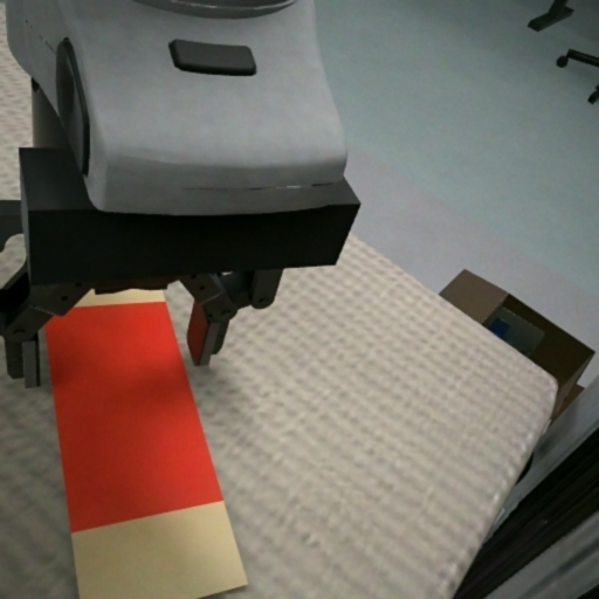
From the camera's point of view, which is nearer: pixel column 159, row 566 or pixel column 46, row 53? Format: JSON
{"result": "pixel column 46, row 53"}

Pixel column 176, row 536 is how far from the camera, in mm? Format: JSON
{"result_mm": 279}

depth of pixel column 109, row 359
(Unit: mm) Format: JSON
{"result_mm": 334}

How much more remote from the camera is pixel column 530, row 339 than pixel column 133, row 351, in mm? Format: JSON
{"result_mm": 808}

distance from camera to pixel column 318, row 169, in mm? Format: JSON
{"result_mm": 157}

